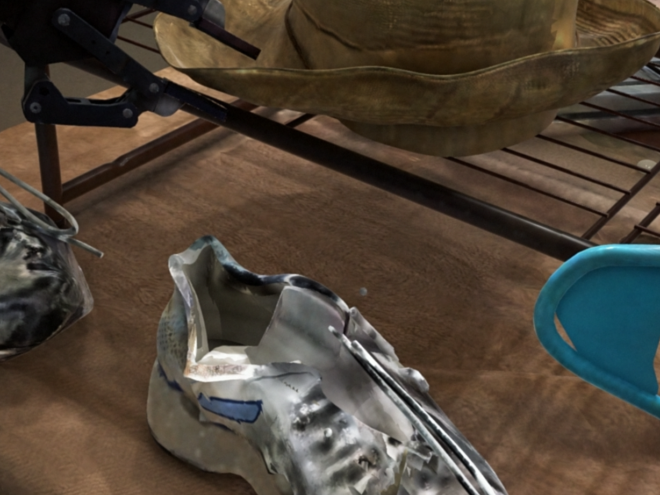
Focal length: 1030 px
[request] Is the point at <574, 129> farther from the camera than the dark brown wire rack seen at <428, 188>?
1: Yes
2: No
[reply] 1
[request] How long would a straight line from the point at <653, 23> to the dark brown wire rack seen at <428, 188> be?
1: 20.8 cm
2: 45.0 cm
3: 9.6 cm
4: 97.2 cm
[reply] 1
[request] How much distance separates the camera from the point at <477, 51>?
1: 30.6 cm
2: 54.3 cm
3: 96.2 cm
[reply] 2
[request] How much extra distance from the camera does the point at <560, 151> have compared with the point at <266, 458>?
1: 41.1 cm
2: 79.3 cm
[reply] 1
